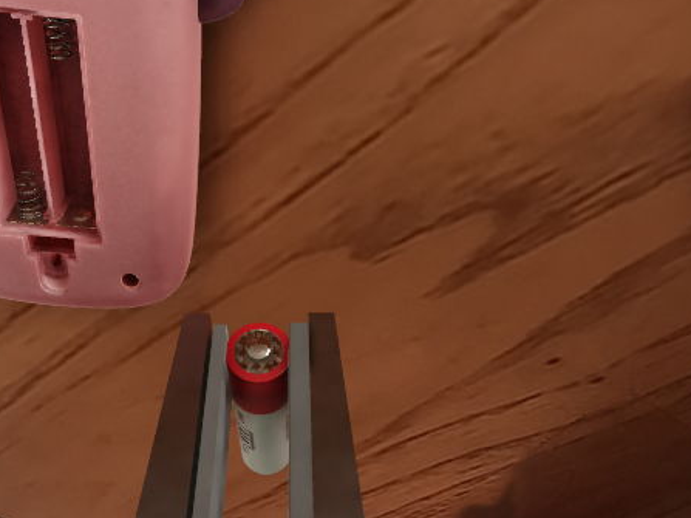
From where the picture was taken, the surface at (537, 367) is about twenty-two centimetres away.
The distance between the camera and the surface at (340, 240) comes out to nineteen centimetres.
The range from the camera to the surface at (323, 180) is seventeen centimetres.
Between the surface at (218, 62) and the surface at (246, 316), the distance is eight centimetres.
